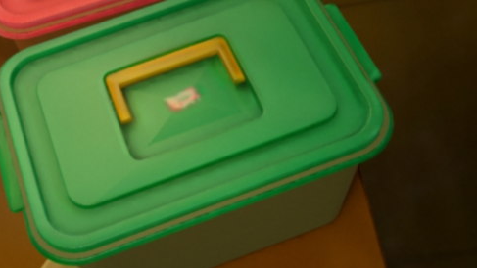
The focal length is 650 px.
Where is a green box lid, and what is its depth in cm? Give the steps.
Pixel: (125, 135)
Edges: (1, 177), (361, 43)
Size in the image = √((361 - 1)² + (177 - 43)²) = 384 px
Actual size ≈ 36.1 cm
Distance = focal length × actual size / size in the image = 650 × 36.1 / 384 = 61.1 cm
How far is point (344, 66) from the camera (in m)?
0.606
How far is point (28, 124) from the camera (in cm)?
62.0
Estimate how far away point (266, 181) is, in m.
0.557
